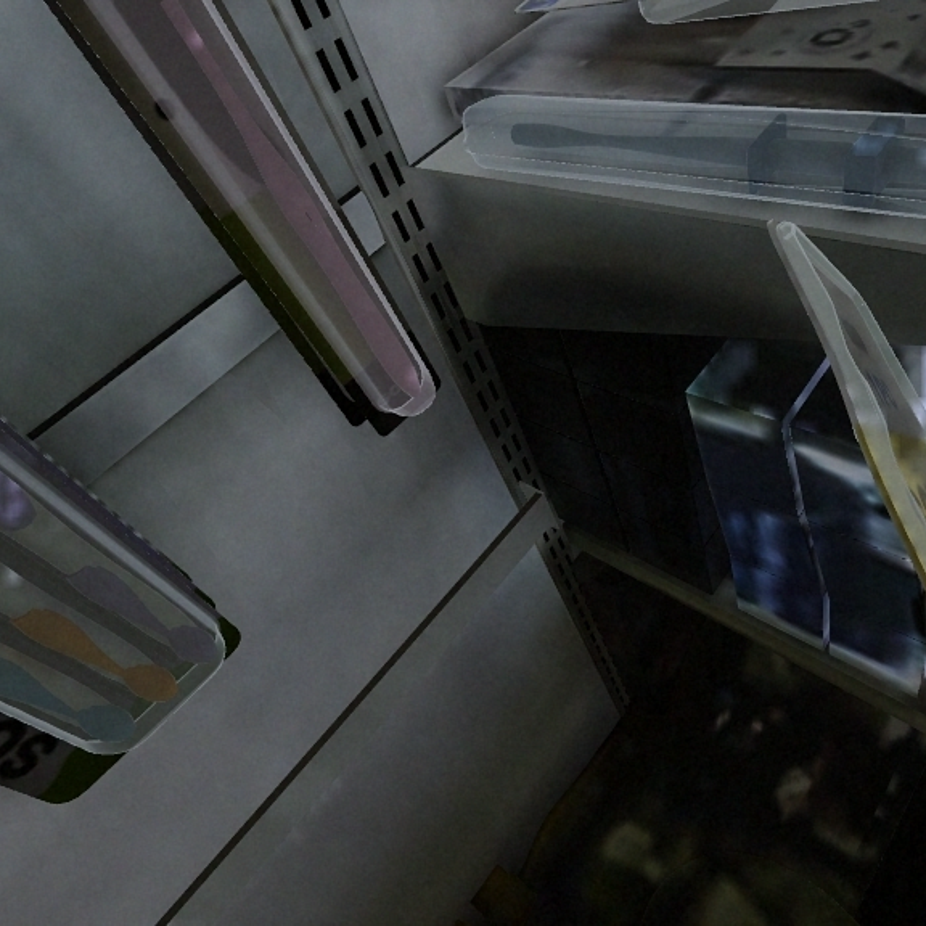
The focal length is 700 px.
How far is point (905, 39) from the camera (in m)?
0.24
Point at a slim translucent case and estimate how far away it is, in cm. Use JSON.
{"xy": [867, 158], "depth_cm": 19.7}
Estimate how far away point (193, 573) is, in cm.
33.3
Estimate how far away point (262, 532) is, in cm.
35.4
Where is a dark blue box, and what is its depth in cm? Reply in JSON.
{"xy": [790, 602], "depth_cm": 40.8}
